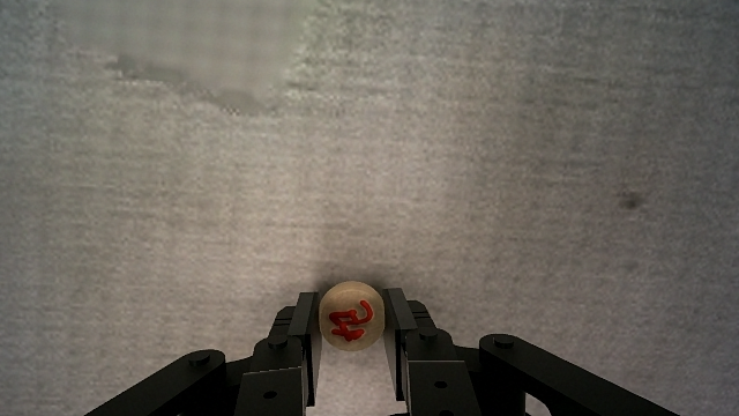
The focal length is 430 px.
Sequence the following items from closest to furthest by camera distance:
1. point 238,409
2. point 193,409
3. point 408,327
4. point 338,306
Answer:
point 238,409 → point 193,409 → point 408,327 → point 338,306

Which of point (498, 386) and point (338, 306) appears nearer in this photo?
point (498, 386)

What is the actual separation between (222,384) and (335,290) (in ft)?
0.177

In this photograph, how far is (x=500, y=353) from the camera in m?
0.103

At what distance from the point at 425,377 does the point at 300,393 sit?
25mm

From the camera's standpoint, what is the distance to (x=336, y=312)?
0.485 feet

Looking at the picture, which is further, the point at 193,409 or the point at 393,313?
the point at 393,313

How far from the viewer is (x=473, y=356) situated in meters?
0.112

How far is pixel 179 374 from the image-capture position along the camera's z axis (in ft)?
0.320

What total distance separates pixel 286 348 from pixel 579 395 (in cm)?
6.7

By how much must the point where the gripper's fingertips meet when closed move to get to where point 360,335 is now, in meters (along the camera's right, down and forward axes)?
(0.003, 0.004, 0.000)

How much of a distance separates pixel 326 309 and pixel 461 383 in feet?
0.238

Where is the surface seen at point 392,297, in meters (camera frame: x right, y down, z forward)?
(0.008, 0.030, 0.143)

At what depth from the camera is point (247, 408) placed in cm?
7.7

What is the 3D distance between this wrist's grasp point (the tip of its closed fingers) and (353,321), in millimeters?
2

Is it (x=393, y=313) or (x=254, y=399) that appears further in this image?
(x=393, y=313)

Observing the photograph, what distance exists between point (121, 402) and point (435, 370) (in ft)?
0.213

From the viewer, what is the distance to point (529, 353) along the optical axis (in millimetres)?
103

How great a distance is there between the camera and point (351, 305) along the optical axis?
0.484 feet

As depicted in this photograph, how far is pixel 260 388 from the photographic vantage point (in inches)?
3.25

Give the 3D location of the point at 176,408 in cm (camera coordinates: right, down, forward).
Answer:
(-4.1, 4.2, 9.0)

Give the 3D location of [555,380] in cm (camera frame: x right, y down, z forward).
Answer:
(4.0, 3.7, 9.1)

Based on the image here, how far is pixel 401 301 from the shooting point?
14.0 cm

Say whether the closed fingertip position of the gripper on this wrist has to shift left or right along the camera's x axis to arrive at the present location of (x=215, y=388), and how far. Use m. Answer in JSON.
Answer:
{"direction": "left", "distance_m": 0.030}

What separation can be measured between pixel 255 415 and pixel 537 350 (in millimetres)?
67

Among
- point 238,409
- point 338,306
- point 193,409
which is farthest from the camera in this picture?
point 338,306
